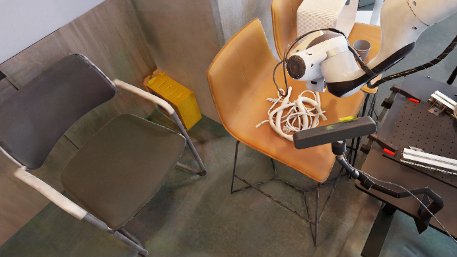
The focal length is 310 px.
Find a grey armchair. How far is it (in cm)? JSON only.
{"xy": [38, 113], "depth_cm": 128.3}
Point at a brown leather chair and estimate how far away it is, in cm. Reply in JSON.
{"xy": [251, 81], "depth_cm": 128.4}
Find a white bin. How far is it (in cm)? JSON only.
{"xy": [329, 8], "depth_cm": 116.0}
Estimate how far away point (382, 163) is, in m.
1.053
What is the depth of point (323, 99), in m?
1.264
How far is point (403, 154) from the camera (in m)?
1.026
